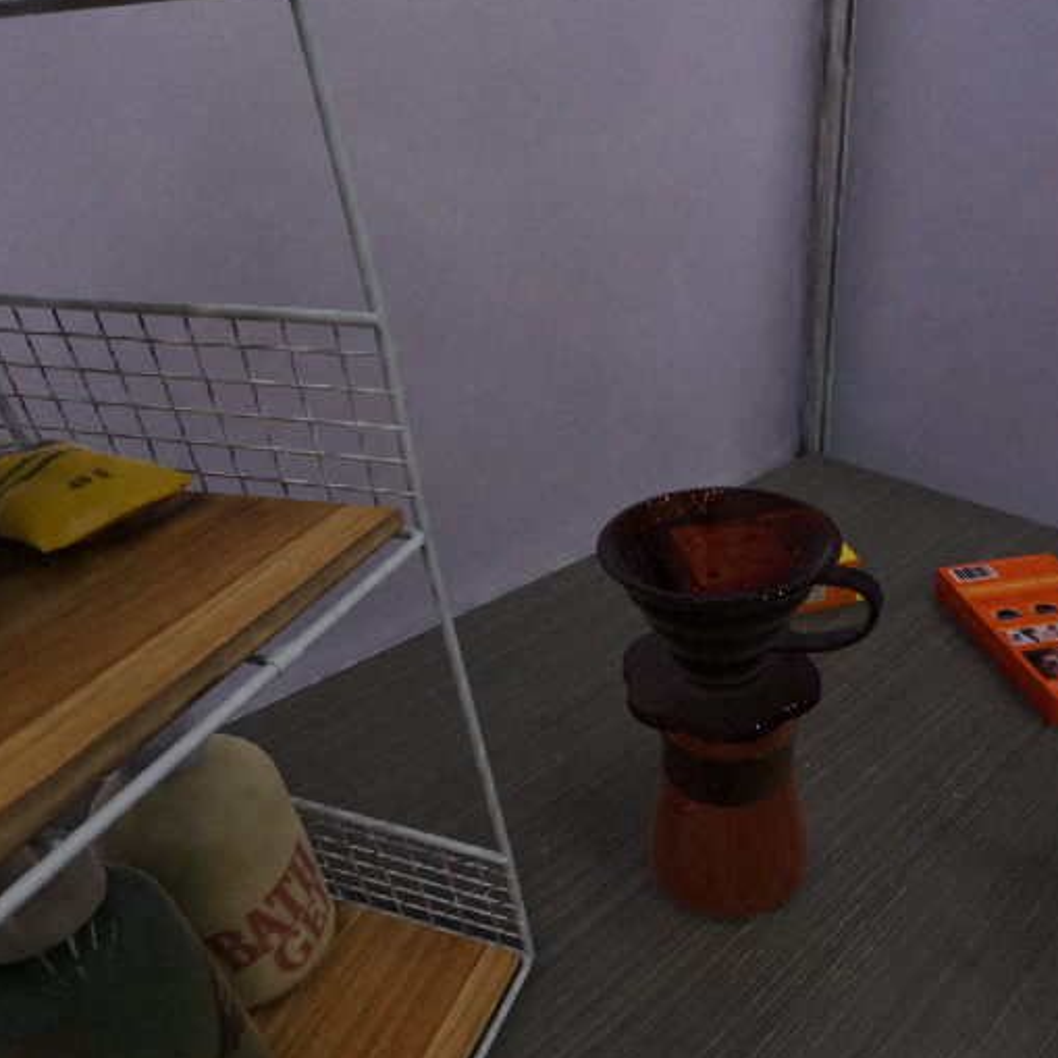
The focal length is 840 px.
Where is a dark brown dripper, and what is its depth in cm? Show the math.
Pixel: (722, 556)
Edge pixels: (722, 486), (771, 733)
Apparent size = √((771 − 722)² + (733 − 486)²) = 252 px
Actual size ≈ 12.2 cm
Distance from the camera = focal length × actual size / apparent size = 840 × 12.2 / 252 = 40.7 cm
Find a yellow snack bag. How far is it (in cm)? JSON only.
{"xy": [9, 495], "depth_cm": 26.3}
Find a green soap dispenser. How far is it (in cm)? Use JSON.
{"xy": [82, 963], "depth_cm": 27.4}
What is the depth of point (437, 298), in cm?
63.3
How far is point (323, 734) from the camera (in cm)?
59.0
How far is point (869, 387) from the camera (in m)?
0.932
